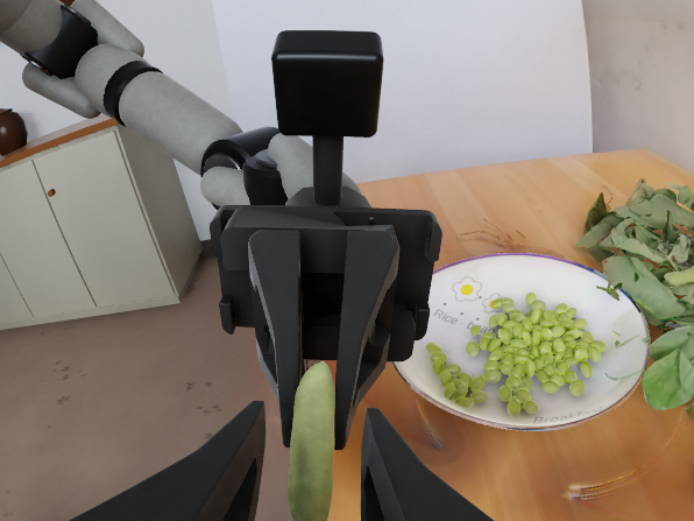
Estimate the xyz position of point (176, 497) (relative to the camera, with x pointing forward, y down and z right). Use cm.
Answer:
(5.7, 3.4, -2.5)

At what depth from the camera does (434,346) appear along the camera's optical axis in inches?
13.70

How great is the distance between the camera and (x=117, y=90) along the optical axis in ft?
1.159

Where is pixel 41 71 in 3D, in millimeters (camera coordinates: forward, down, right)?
(365, -198, -310)

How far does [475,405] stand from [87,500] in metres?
1.297

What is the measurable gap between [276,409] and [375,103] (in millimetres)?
1284

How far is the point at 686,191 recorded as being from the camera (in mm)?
369

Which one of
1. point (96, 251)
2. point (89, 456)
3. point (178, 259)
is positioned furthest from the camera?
point (178, 259)

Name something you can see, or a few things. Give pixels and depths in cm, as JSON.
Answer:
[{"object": "green pod", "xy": [310, 427], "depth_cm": 12.3}]

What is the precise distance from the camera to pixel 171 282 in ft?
6.104

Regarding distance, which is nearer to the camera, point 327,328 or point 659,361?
point 327,328

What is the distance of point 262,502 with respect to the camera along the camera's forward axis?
3.399ft

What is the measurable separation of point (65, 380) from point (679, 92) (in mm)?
2115

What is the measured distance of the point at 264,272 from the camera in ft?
0.529

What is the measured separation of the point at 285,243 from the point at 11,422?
188.8 cm

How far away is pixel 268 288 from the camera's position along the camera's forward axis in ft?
0.514

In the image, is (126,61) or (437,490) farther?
(126,61)

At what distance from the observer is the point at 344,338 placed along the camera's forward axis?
14.5 centimetres
